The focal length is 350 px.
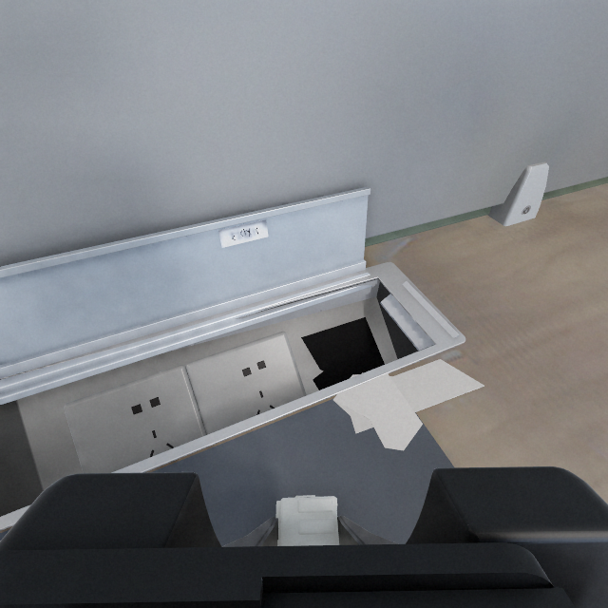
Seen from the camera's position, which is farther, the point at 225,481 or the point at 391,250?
the point at 391,250

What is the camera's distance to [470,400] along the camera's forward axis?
23.1 cm

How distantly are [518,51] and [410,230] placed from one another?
157 millimetres

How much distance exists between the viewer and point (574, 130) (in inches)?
13.46

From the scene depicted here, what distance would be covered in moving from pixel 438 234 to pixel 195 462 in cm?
31.1

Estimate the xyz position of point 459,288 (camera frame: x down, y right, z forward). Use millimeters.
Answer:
(-14, 137, 308)

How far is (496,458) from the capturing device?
0.671ft

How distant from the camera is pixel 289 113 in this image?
222 millimetres

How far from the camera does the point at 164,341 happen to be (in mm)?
264

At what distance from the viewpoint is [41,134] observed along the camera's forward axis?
0.179 metres

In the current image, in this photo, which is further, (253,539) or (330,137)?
(330,137)

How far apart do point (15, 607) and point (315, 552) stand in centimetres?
2.8

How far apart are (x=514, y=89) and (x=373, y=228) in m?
0.152

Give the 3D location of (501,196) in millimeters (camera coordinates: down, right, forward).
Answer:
(-113, 206, 364)

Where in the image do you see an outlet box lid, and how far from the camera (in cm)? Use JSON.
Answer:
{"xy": [284, 241], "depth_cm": 27.4}

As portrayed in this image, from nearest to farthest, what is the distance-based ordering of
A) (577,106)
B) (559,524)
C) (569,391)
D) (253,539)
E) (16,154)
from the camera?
(559,524) < (253,539) < (16,154) < (569,391) < (577,106)

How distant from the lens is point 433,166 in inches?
11.80

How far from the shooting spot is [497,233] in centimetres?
37.0
